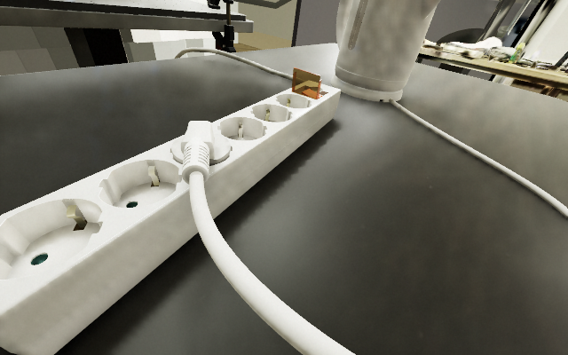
the camera and the kettle power cable @ x=283, y=318 less than 4cm apart?
no

Distance, the kettle power cable @ x=283, y=318 to the spot at x=265, y=332 in centimetres? Number only.
7.2

How far into the scene is the extension cord cable @ x=248, y=63, counting from the camera in centimetres? Number only.
45.2

Work out which of the spot at x=312, y=156 and the spot at x=220, y=342 is closer to the camera.
spot at x=220, y=342

Need depth of the spot at x=253, y=352 from the camera. (Unit: centimetres) Number only.
10.3

Give me the depth of the spot at x=478, y=328. (Unit: centimetres) Number only.
12.4

Is the spot at x=103, y=194 more in the foreground than the spot at x=291, y=207?
yes

Could you estimate how far the spot at x=265, y=332 is from the camera in centimetres? Number only.
11.0

